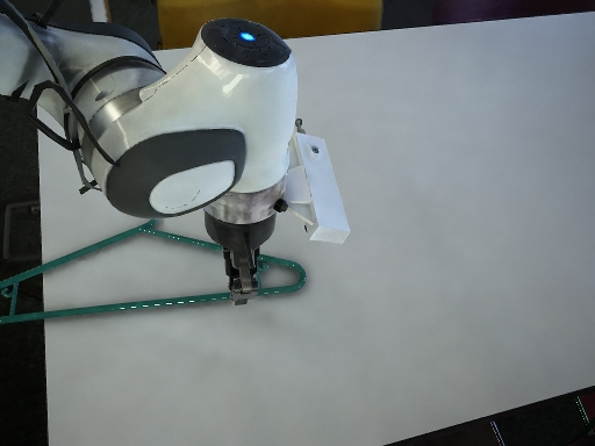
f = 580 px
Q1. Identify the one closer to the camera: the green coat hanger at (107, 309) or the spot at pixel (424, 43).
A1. Closer: the green coat hanger at (107, 309)

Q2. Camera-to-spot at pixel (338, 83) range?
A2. It's roughly 102.0 centimeters from the lens.

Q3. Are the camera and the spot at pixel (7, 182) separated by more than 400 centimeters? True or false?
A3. false

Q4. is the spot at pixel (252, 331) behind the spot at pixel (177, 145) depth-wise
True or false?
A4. true

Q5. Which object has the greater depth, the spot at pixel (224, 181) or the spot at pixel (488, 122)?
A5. The spot at pixel (488, 122) is further away.

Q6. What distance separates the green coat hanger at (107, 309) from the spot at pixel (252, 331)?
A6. roughly 17.6 centimeters

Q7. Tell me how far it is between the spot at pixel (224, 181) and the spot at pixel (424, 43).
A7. 79.8 centimeters

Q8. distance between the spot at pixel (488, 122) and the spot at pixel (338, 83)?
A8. Around 26.8 centimeters.

